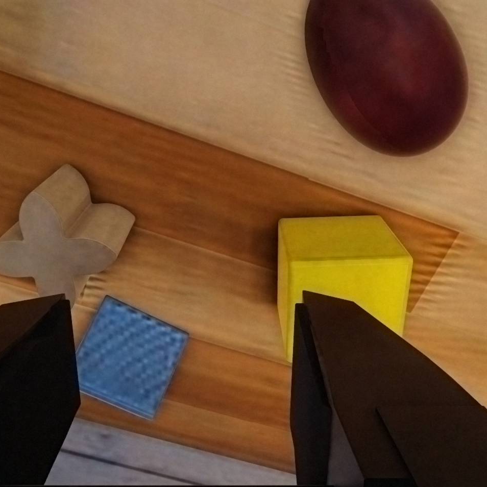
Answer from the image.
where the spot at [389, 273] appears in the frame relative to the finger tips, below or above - above
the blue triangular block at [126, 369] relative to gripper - 2.1 centimeters to the left, 3.3 centimeters down, 4.9 centimeters forward
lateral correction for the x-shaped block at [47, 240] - left
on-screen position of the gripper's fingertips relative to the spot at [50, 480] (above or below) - above
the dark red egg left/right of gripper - right
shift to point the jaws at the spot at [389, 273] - 4.6 centimeters to the right, 0.5 centimeters up
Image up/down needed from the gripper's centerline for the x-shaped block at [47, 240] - up
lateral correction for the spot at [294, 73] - right
